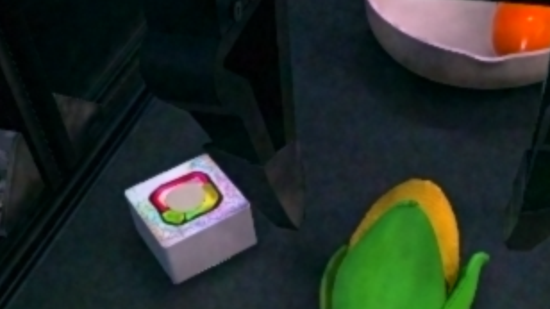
Please report the distance between the lens and the spot at 177,268. I need it in centimetres.
Answer: 31.7
Please compute the straight-line distance between the spot at 177,268 and the spot at 372,193. I need it in centimetres.
Answer: 8.7
the depth at the spot at 254,63? I need it in centimetres.
Answer: 24.5
If I'm looking through this camera, how far away is the spot at 350,286? I need it in centimetres.
Answer: 26.3
I'd like the distance from the camera to the spot at 372,193. I need it in centimetres.
Answer: 34.7
The spot at 168,306 closer than the spot at 549,192?
Answer: No
distance the spot at 549,192 and the spot at 254,63
I need it in centimetres.
Answer: 9.0
Tell me if the spot at 461,222 is beyond 49 cm from the camera.
Answer: No
